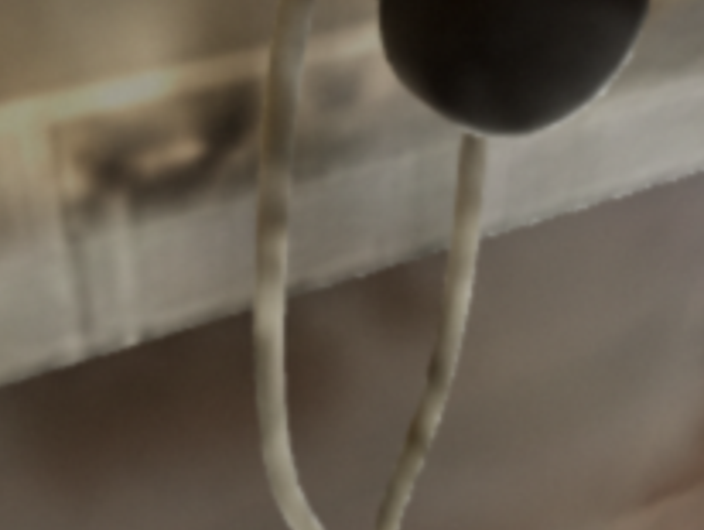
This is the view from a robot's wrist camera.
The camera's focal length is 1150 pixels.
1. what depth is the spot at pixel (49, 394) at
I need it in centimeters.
15.5 cm
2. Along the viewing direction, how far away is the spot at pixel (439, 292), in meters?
0.184 m
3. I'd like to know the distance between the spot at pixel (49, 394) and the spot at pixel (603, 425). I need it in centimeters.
11.6 cm
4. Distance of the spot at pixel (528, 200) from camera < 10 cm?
No
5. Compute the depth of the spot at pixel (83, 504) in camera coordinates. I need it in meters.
0.168 m
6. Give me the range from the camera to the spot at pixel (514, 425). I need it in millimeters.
212 mm
